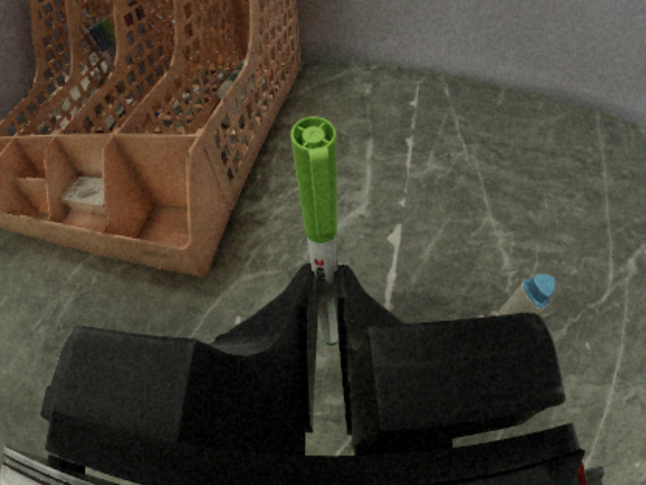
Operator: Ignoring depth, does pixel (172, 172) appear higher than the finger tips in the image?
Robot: Yes
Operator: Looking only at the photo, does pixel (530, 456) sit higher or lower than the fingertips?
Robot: Lower
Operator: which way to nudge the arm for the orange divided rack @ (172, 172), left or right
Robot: Left
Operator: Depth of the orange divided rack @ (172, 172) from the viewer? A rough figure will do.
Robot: 10 inches
